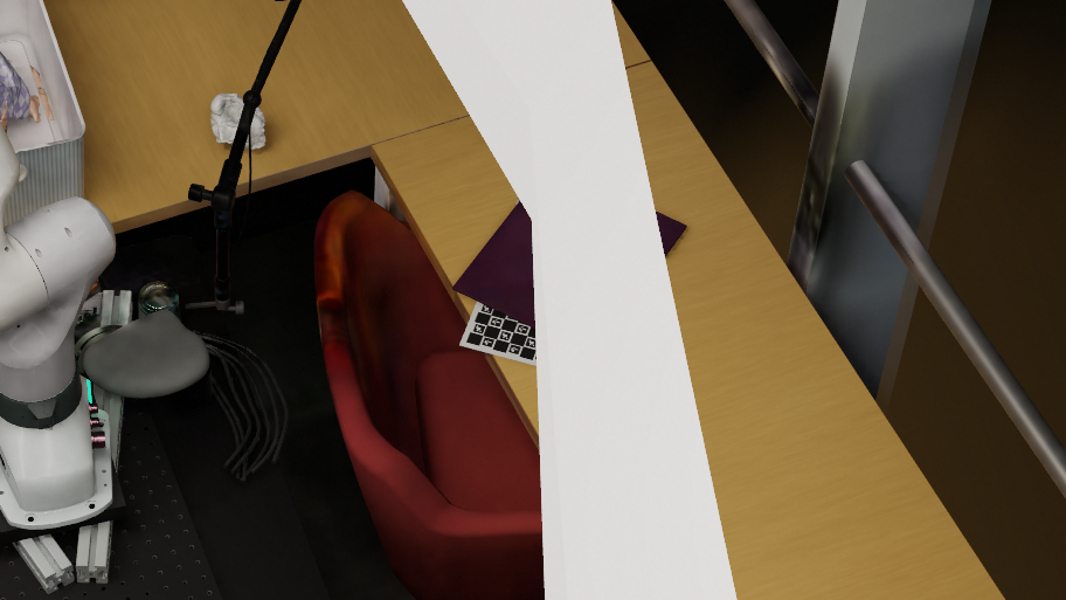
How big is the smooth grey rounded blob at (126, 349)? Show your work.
Real size ≈ 18.9 cm
Opposite edges: (79, 339), (210, 367)
Apparent size = sqrt((210 - 79)^2 + (367 - 339)^2) = 134 px
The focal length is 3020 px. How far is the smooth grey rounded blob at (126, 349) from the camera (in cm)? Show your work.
Depth = focal length * real size / apparent size = 3020 * 18.9 / 134 = 426.0 cm
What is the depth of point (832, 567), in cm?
406.8
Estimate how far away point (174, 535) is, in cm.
398.9
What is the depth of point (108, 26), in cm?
456.0
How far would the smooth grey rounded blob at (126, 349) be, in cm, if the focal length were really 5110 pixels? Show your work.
Depth = focal length * real size / apparent size = 5110 * 18.9 / 134 = 720.7 cm
